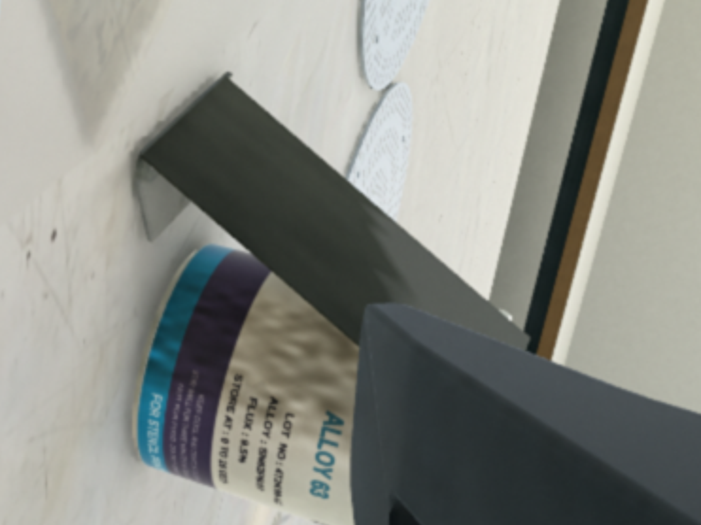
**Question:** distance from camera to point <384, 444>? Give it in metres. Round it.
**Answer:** 0.09 metres, roughly.

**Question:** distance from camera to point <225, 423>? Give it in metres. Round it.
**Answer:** 0.32 metres, roughly.

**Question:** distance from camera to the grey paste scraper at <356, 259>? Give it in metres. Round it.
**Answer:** 0.30 metres, roughly.

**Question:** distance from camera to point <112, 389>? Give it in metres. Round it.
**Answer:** 0.31 metres, roughly.

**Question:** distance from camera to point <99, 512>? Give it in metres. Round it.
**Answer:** 0.33 metres, roughly.

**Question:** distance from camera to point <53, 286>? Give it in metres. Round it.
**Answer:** 0.26 metres, roughly.

